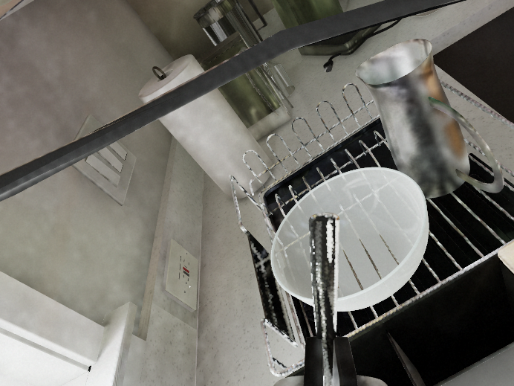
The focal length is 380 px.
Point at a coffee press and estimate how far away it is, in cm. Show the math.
Location: (231, 19)
Edges: (209, 38), (256, 7)
Size in pixels = √((256 - 209)² + (38 - 7)²) = 56 px
Real size ≈ 18.3 cm
Depth = focal length · real size / size in pixels = 380 · 18.3 / 56 = 124.2 cm
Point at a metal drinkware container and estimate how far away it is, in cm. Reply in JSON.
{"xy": [404, 88], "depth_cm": 36.6}
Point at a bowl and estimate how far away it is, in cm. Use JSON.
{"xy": [362, 194], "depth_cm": 48.8}
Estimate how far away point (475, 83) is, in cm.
102.6
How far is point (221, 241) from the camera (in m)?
0.797
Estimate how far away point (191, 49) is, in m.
1.377
